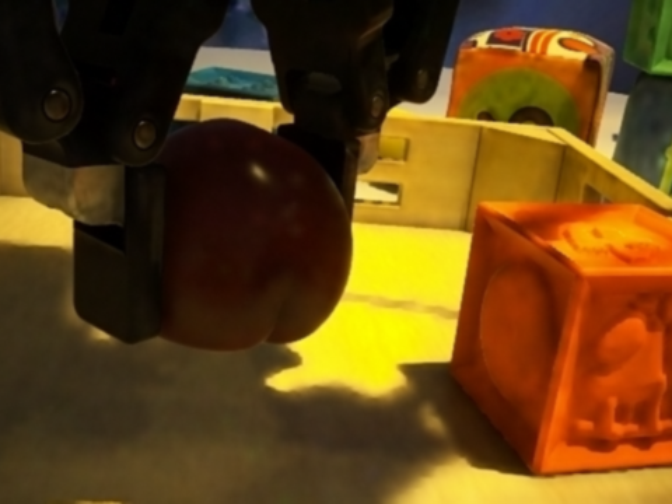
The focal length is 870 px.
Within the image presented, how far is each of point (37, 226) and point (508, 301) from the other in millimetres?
198

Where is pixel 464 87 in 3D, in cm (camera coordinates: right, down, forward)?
(6.9, -8.9, 46.6)

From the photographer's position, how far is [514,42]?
0.458 meters

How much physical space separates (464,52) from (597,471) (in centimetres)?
29.8

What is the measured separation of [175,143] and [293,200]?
28 millimetres

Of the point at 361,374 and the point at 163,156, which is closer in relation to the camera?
the point at 163,156

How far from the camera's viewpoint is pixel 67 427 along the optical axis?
0.205m

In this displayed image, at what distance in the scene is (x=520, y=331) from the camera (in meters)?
0.216

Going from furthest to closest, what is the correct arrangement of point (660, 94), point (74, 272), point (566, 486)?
point (660, 94)
point (566, 486)
point (74, 272)

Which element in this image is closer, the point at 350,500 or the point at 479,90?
the point at 350,500

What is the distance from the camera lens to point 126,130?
0.150 metres

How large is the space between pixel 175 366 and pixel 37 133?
0.115 meters

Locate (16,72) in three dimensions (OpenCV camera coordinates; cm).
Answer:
(-4.8, -2.7, 13.1)

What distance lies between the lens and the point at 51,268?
0.976ft

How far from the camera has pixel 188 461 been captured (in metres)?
0.197

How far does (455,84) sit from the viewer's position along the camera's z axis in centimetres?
46.8

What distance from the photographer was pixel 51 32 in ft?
0.437
